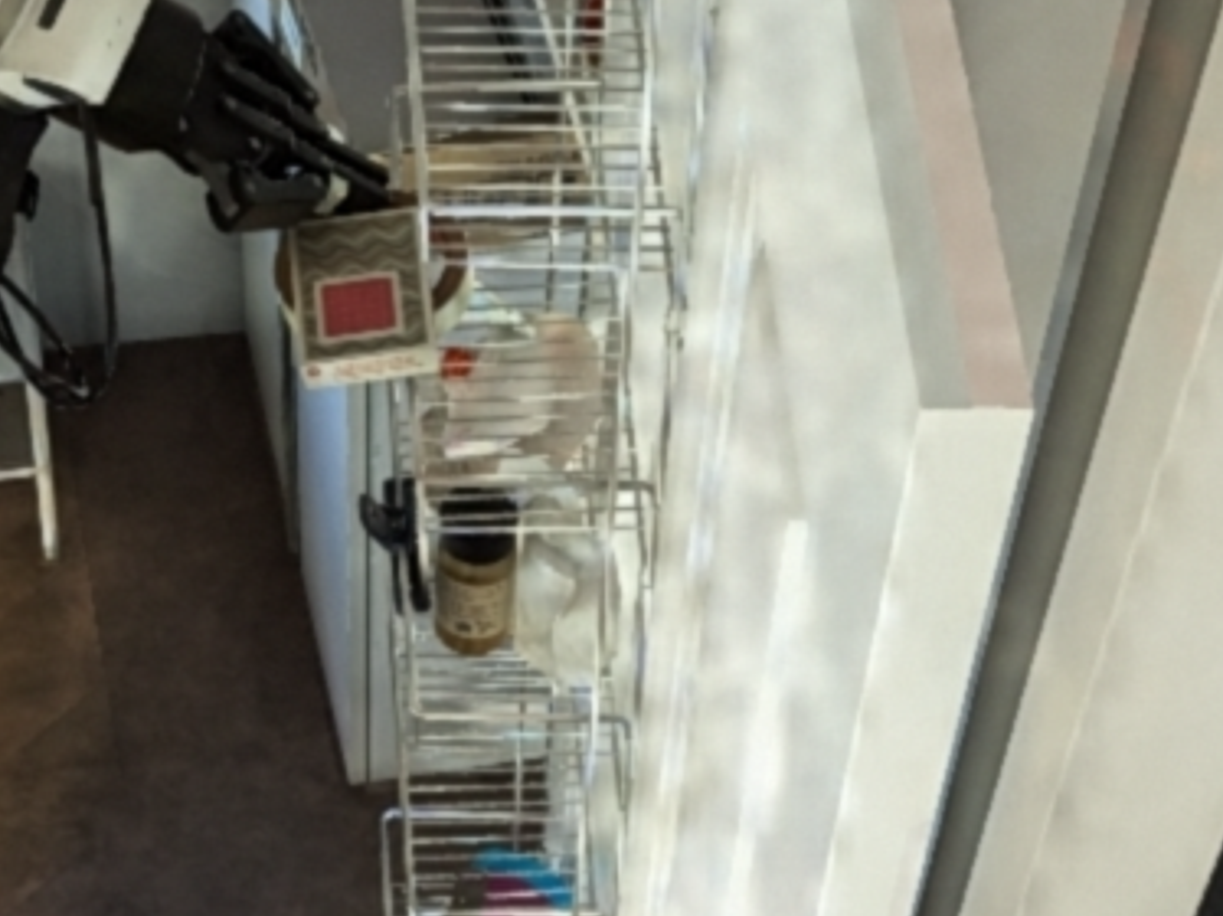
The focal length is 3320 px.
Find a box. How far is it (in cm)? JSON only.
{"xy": [374, 282], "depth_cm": 159.8}
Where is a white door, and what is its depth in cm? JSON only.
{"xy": [681, 816], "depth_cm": 164.5}
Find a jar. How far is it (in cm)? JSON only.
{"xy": [469, 613], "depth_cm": 184.8}
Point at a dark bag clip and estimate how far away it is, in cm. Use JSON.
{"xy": [374, 525], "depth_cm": 181.8}
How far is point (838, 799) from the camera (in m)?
1.16
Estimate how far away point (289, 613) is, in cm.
344.5
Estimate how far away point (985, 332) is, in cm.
101.3
